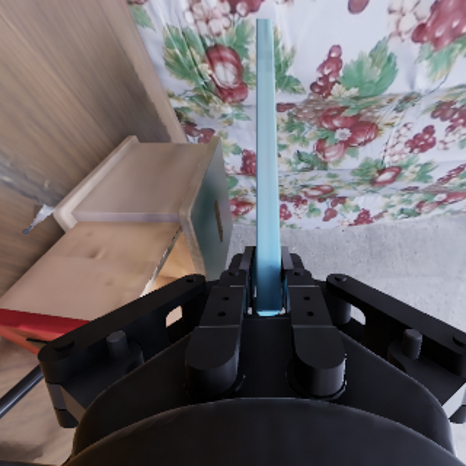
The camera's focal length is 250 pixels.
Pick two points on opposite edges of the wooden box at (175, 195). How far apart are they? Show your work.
Actual span ≈ 16.6 cm
Edge pixels: (94, 167), (231, 214)
Span in the image = sqrt((231 - 94)^2 + (214 - 167)^2) = 145 px
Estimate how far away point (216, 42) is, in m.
0.343
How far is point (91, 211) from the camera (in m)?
0.209
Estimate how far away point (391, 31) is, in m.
0.333
